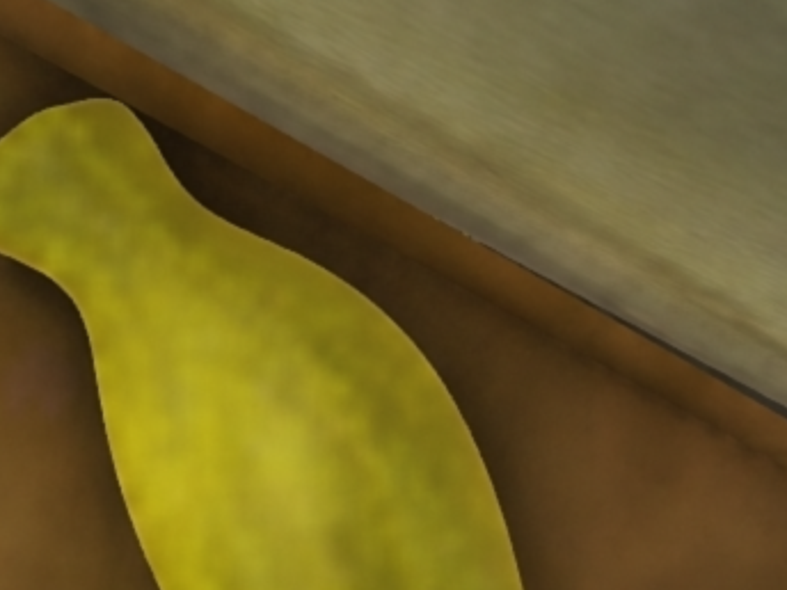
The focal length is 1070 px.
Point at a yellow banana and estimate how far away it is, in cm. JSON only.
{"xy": [289, 440], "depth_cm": 7.2}
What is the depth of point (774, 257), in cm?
6.7
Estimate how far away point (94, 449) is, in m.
0.097
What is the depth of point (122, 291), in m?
0.076
